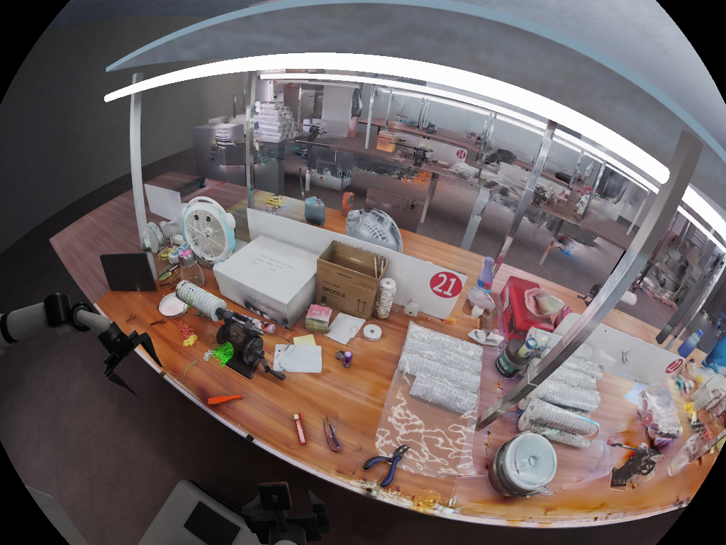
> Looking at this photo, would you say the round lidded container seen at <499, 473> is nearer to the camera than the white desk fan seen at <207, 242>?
yes
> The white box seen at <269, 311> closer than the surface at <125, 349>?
no
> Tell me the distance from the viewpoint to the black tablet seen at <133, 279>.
Looks like 776 mm.
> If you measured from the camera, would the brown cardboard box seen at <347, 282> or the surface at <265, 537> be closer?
The surface at <265, 537>, by the look of it.
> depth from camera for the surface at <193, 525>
592 mm, roughly.
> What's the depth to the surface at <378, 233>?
It's about 907 mm away.
